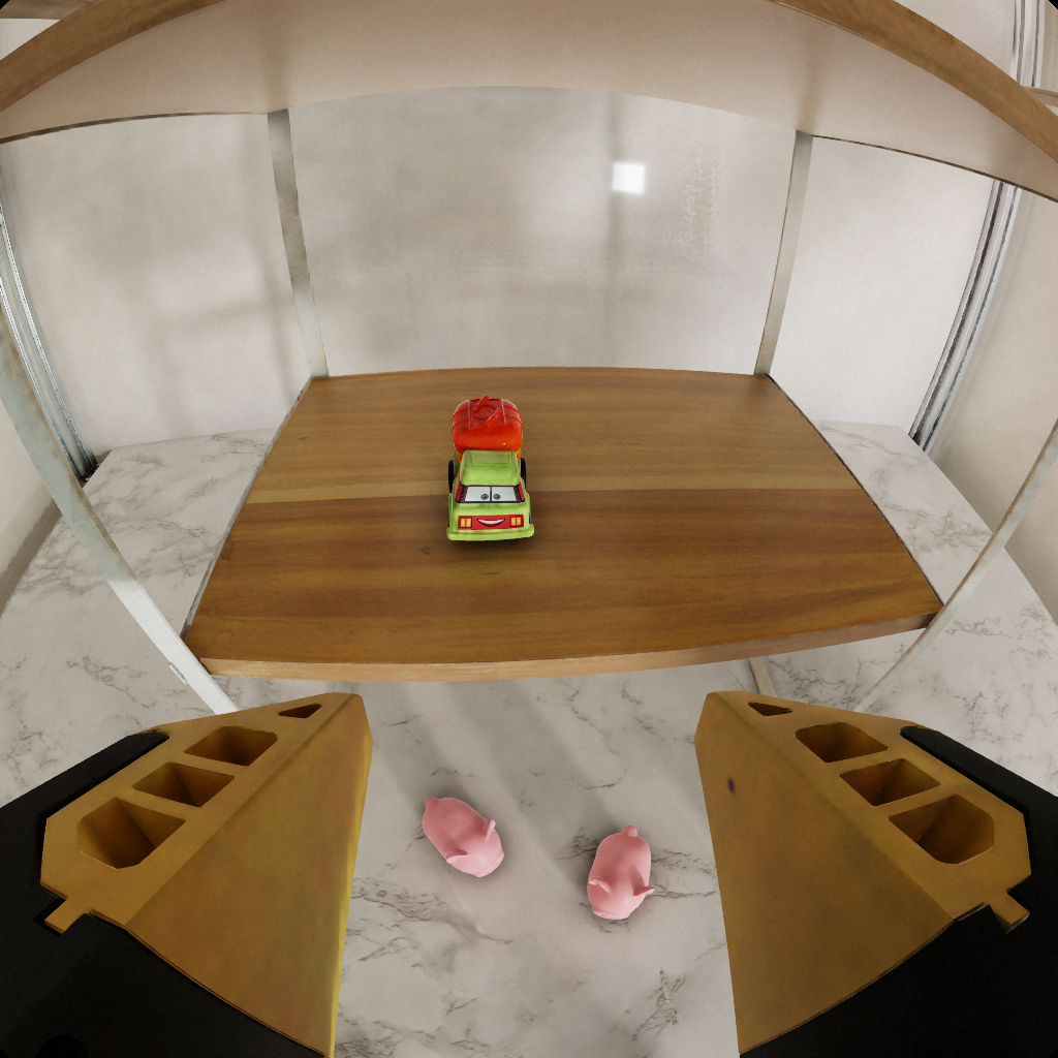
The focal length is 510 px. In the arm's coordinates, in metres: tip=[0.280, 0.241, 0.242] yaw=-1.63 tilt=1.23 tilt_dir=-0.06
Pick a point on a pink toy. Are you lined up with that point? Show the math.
Pink toy: at (624, 863)
Where the gripper would land if lowered straight down: (521, 875)
Error right in the image ≈ 0.050 m
Error up in the image ≈ 0.001 m
Image right, in the arm's axes = (cos(yaw), sin(yaw)) = (cos(-1.63), sin(-1.63)) = (-0.059, -0.998)
Image up, in the arm's axes = (-sin(yaw), cos(yaw)) = (0.998, -0.059)
Move = error right · image right + error up · image up = 0.050 · (-0.059, -0.998) + 0.001 · (0.998, -0.059) = (-0.002, -0.050) m
Target = tip + move = (0.280, 0.241) + (-0.002, -0.050) = (0.278, 0.191) m
Distance to move = √((-0.002)² + (-0.050)²) = 0.050 m
Lined up (within 0.02 m)? 0.050 ≥ 0.02, so no
